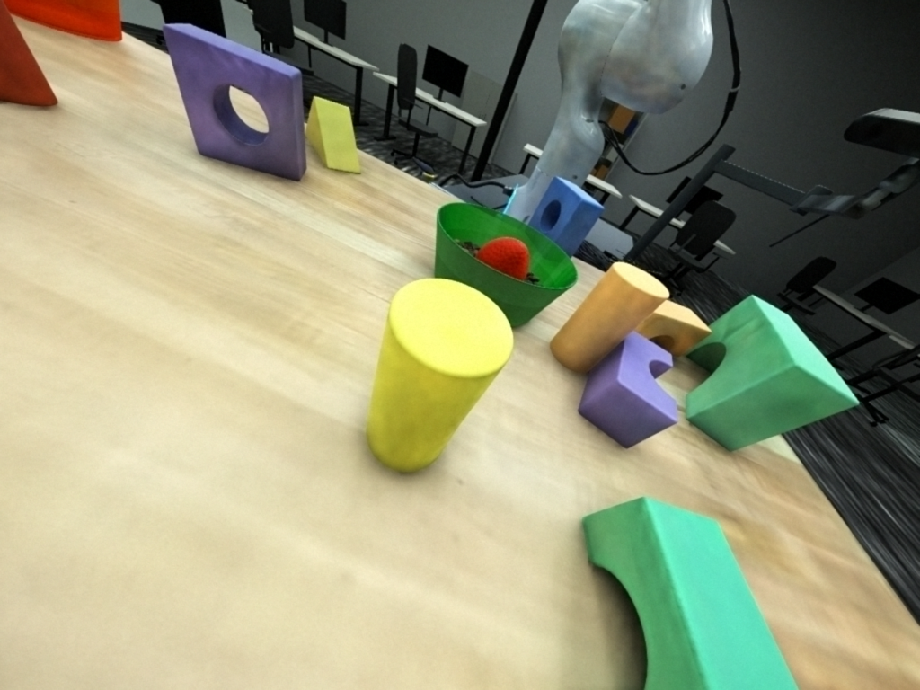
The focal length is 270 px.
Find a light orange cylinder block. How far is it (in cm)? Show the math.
Position in the image: (587, 340)
Endpoints: (585, 298), (625, 337)
Size in the image = sqrt((625 - 585)^2 + (337 - 298)^2) = 56 px
Actual size ≈ 3.7 cm
Distance = focal length * actual size / size in the image = 270 * 3.7 / 56 = 17.8 cm
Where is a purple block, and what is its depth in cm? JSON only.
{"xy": [247, 68], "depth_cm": 19.8}
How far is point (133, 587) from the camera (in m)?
0.073
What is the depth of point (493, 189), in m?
0.926
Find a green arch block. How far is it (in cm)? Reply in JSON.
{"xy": [690, 620], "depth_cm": 7.9}
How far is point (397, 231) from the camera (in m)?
0.261
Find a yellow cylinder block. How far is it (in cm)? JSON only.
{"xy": [433, 349], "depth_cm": 6.8}
